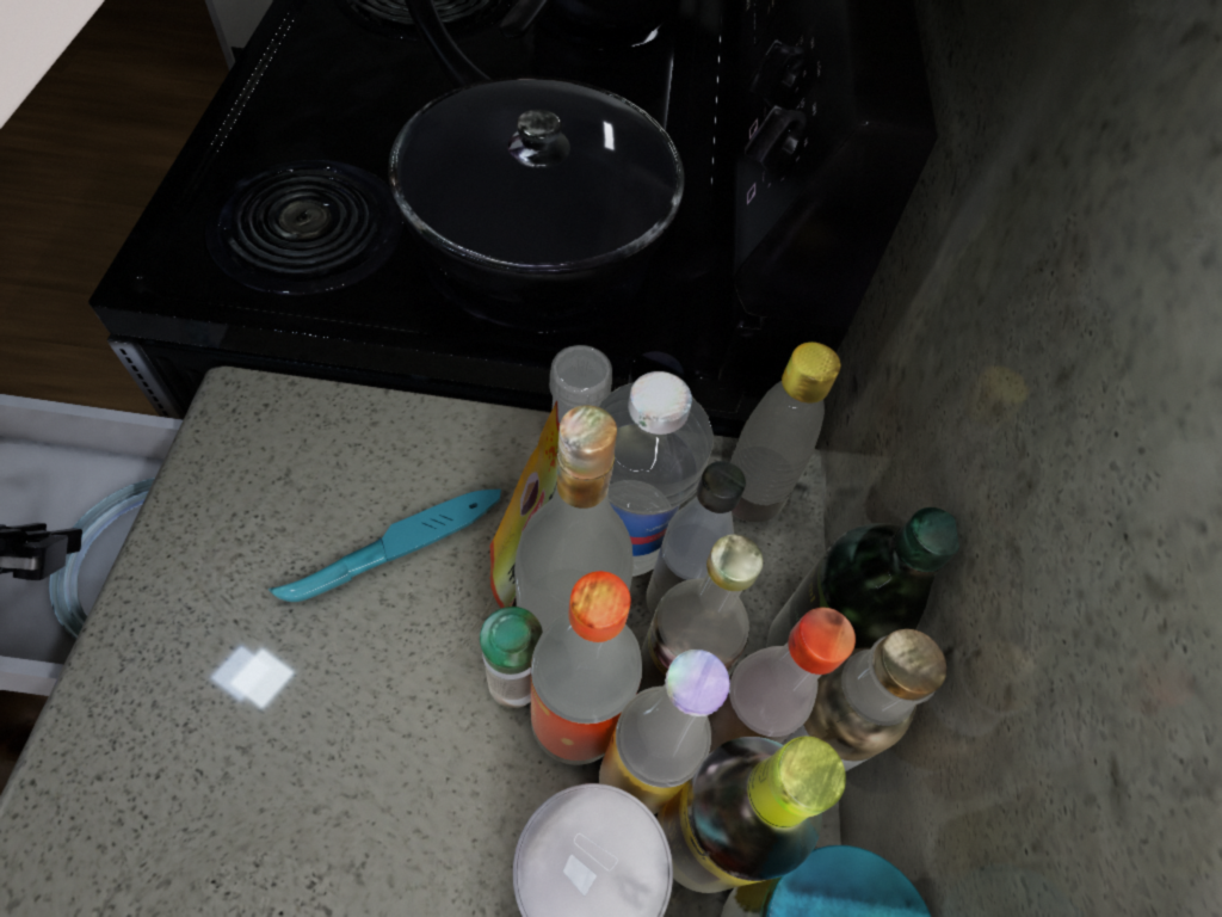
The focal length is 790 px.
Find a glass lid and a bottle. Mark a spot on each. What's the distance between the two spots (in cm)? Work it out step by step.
Glass lid: pixel (516, 203), depth ≈ 68.3 cm
Bottle: pixel (668, 750), depth ≈ 41.5 cm
Difference across the image ≈ 39.1 cm
Depth difference = 68.3 - 41.5 = 26.8 cm
Straight-line distance = √(difference across the image² + depth difference²) = √(39.1² + 26.8²) = 47.4 cm
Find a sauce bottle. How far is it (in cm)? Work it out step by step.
Location: (765, 453)
Edge pixels: (749, 415), (815, 448)
Apparent size = √((815 - 749)² + (448 - 415)²) = 74 px
Real size ≈ 5.7 cm
Distance from the camera = focal length · real size / apparent size = 790 · 5.7 / 74 = 60.9 cm
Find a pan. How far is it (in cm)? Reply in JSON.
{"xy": [584, 289], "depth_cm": 70.1}
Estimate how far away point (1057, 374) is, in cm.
37.2
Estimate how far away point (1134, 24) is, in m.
0.35
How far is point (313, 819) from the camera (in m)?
0.55
